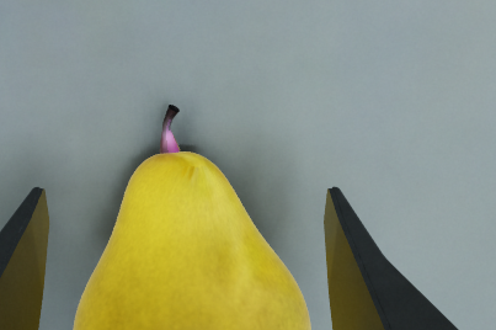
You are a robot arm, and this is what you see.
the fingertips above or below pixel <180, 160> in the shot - Below.
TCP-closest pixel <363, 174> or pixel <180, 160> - Pixel <180, 160>.
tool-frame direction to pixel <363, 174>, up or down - Down.
